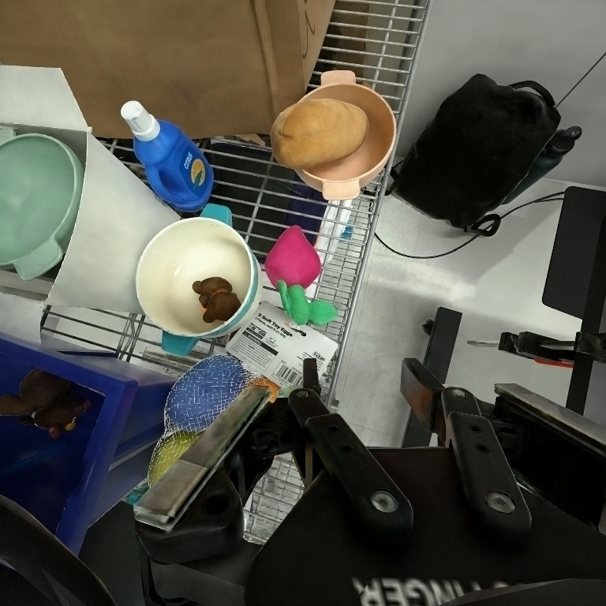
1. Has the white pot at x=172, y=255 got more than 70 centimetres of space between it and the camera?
Nope.
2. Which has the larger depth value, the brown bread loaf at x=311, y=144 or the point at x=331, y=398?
The point at x=331, y=398.
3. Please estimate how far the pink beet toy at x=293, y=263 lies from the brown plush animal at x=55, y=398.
Approximately 29 centimetres.
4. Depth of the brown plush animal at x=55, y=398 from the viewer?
Approximately 30 centimetres.
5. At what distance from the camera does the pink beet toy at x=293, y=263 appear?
Approximately 30 centimetres.
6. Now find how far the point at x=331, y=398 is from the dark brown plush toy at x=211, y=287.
Approximately 18 centimetres.
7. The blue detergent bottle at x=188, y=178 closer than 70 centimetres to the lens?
Yep.
